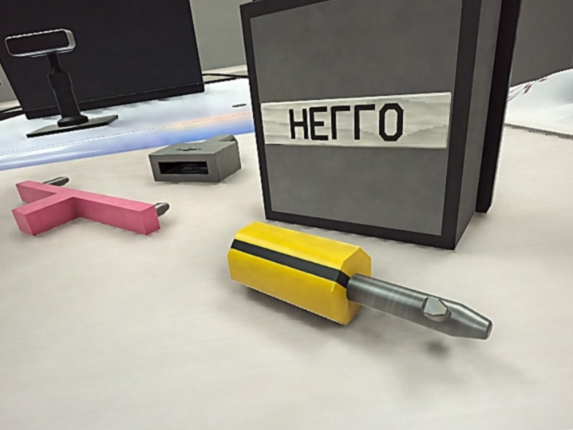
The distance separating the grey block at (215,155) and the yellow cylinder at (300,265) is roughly 116 mm.
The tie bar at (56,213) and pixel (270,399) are 134 mm apart.
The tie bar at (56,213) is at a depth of 154 mm.
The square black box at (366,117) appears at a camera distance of 107 mm.
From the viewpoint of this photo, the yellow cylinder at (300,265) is 81 mm away.
